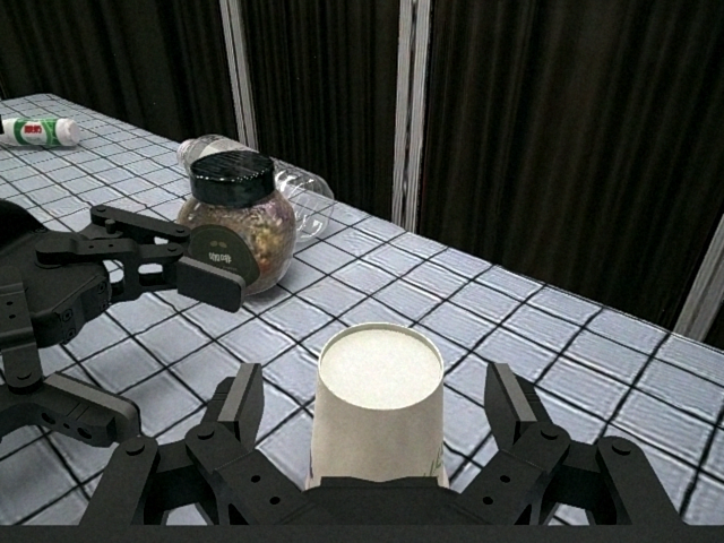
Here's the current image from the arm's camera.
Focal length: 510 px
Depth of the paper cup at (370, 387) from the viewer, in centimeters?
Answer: Roughly 20.5 centimeters from the viewpoint.
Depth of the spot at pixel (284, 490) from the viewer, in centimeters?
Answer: Roughly 12.2 centimeters from the viewpoint.
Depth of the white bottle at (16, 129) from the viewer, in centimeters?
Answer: Roughly 68.8 centimeters from the viewpoint.
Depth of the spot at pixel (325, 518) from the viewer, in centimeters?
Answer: Roughly 11.1 centimeters from the viewpoint.
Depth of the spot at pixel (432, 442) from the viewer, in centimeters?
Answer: Roughly 21.2 centimeters from the viewpoint.
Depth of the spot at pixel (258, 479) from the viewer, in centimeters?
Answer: Roughly 12.7 centimeters from the viewpoint.
